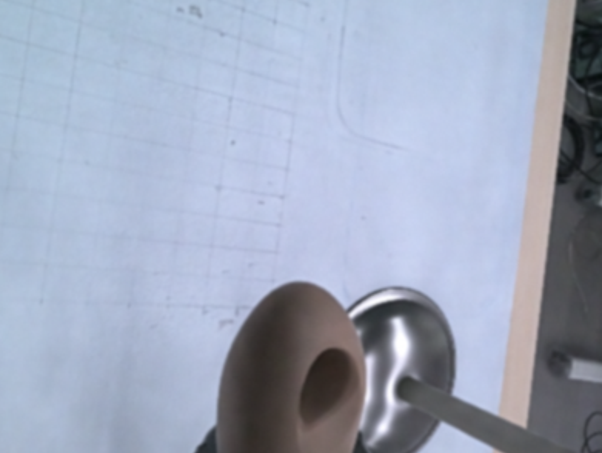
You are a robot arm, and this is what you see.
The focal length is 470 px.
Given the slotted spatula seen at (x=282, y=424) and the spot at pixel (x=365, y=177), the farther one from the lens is the spot at pixel (x=365, y=177).
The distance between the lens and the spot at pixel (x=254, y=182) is 31.5 centimeters.
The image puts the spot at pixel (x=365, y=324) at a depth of 36.1 centimeters.
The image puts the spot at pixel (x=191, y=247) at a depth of 29.5 centimeters.
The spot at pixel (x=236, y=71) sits 30.4 centimeters from the camera.
